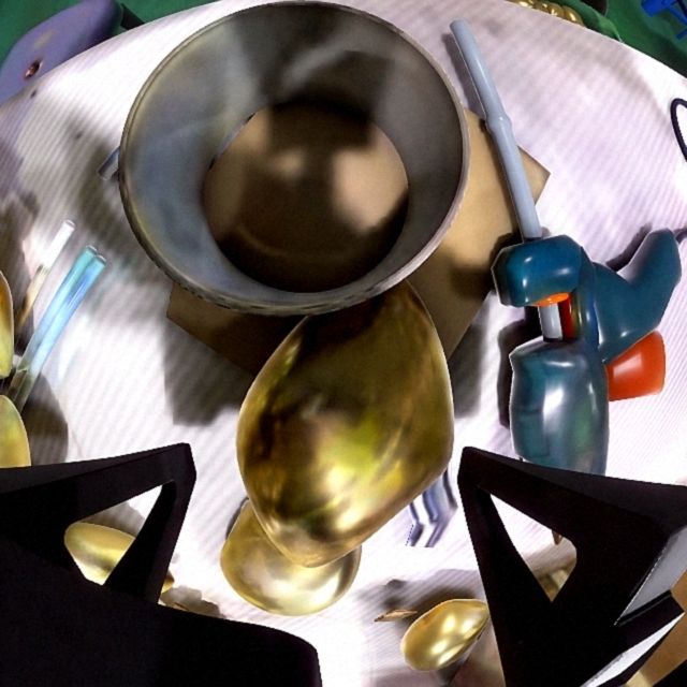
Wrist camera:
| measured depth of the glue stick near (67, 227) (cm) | 11.3 |
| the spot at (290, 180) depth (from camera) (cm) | 11.9 |
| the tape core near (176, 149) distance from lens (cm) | 8.7 |
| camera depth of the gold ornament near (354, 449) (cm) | 9.0 |
